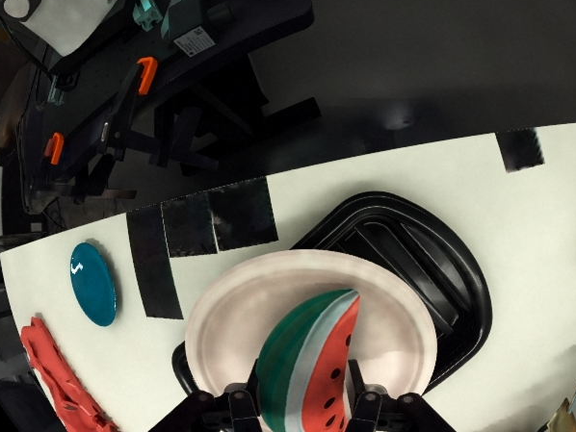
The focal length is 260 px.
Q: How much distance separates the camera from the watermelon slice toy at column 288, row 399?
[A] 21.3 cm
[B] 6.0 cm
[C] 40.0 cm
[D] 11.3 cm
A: D
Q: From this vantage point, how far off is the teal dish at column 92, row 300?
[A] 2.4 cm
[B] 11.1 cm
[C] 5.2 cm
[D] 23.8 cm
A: D
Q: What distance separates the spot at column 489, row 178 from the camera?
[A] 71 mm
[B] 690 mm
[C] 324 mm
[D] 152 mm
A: D
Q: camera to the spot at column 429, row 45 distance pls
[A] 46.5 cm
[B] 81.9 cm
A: B
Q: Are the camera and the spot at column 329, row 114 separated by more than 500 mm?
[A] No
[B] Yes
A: B
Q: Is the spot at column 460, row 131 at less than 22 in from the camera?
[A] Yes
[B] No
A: B
